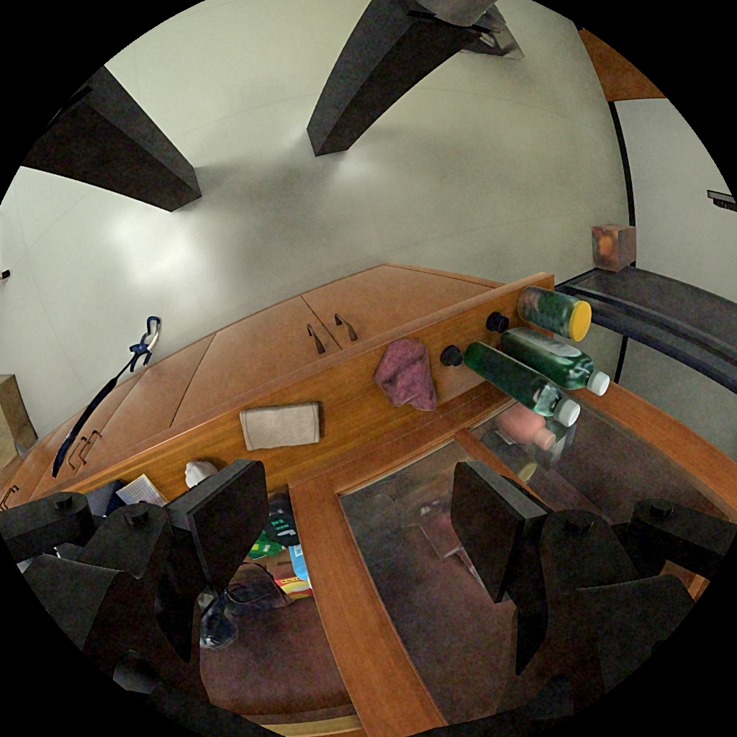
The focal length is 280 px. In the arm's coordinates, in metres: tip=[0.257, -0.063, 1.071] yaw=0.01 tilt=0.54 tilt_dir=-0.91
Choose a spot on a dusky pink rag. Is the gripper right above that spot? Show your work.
Dusky pink rag: pixel (403, 373)
Going straight down, the gripper lands at: (273, 268)
Error right in the image ≈ 0.144 m
Error up in the image ≈ -0.096 m
Image right, in the arm's axes = (cos(yaw), sin(yaw)) = (cos(0.01), sin(0.01)) = (1.000, 0.010)
Image up, in the arm's axes = (-sin(yaw), cos(yaw)) = (-0.010, 1.000)
Move = error right × image right + error up × image up = 0.144 × (1.000, 0.010) + (-0.096) × (-0.010, 1.000) = (0.145, -0.095) m
Target = tip + move = (0.257, -0.063) + (0.145, -0.095) = (0.402, -0.158) m
Length of the move = √(0.145² + (-0.095)²) = 0.173 m
Lined up (within 0.02 m)? 0.173 ≥ 0.02, so no
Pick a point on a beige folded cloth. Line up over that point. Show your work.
Beige folded cloth: pixel (281, 428)
Going straight down, the gripper lands at: (273, 268)
Error right in the image ≈ -0.025 m (measured in the arm's xy plane; from this camera angle, the point appears right of the landing spot)
Error up in the image ≈ -0.153 m
Image right, in the arm's axes = (cos(yaw), sin(yaw)) = (cos(0.01), sin(0.01)) = (1.000, 0.010)
Image up, in the arm's axes = (-sin(yaw), cos(yaw)) = (-0.010, 1.000)
Move = error right × image right + error up × image up = -0.025 × (1.000, 0.010) + (-0.153) × (-0.010, 1.000) = (-0.023, -0.153) m
Target = tip + move = (0.257, -0.063) + (-0.023, -0.153) = (0.234, -0.216) m
Length of the move = √((-0.023)² + (-0.153)²) = 0.155 m
Lined up already (within 0.02 m)? 0.155 ≥ 0.02, so no
